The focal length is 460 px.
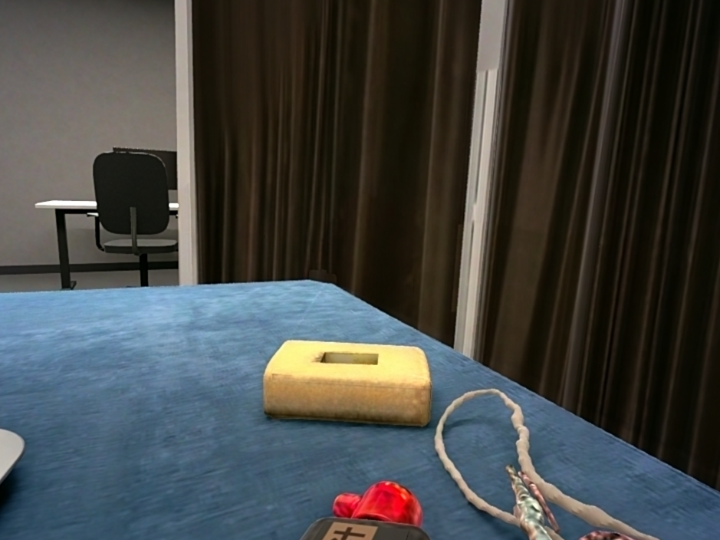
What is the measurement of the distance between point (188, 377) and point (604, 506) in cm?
28.4

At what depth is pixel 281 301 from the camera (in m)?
0.605

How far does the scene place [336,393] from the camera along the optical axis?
282 millimetres

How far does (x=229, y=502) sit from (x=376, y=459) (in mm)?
79

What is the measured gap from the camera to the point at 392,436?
27.3cm

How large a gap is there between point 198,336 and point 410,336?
8.31 inches

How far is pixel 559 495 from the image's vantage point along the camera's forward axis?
0.168m

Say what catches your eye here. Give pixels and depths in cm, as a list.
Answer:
- pale yellow block (307, 365): 29.8 cm

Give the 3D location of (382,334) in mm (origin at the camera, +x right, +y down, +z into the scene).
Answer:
(23, 68, 475)

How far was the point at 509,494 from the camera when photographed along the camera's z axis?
0.729ft

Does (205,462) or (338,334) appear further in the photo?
(338,334)

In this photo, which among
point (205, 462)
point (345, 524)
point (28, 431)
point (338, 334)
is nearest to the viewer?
point (345, 524)

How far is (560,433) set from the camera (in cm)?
28.3

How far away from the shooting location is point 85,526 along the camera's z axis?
0.192 metres

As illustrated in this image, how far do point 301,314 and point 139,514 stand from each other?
0.345 meters

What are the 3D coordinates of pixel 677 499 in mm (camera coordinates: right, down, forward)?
(156, 113, 222)

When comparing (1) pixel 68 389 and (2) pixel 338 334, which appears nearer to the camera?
(1) pixel 68 389

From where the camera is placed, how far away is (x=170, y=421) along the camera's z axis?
28.2 centimetres
